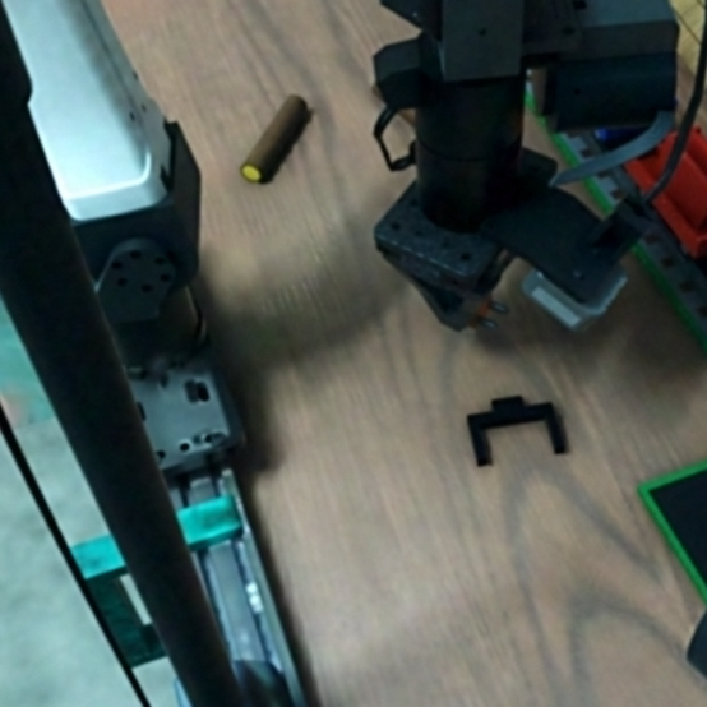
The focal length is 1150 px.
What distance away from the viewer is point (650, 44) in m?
0.551

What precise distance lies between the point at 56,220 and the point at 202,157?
60.8 cm

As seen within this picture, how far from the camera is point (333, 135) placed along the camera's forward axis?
89.4 centimetres

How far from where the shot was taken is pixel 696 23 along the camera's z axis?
0.881 m

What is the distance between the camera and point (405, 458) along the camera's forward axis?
0.707m

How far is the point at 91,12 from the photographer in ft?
1.732

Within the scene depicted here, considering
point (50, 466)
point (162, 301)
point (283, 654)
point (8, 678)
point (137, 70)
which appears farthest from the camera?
point (50, 466)

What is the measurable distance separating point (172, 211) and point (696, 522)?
34.4cm

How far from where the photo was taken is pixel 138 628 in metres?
0.704

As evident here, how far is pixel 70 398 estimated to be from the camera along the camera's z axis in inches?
13.44

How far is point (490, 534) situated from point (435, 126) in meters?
0.242

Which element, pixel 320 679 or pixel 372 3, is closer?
pixel 320 679

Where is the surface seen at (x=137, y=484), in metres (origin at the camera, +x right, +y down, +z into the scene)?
(-0.073, 0.044, 0.384)

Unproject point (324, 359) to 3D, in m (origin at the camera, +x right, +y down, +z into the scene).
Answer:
(-0.019, 0.004, 0.759)

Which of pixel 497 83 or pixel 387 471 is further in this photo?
pixel 387 471

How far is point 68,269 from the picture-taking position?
30.6 centimetres

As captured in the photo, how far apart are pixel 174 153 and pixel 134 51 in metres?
0.402
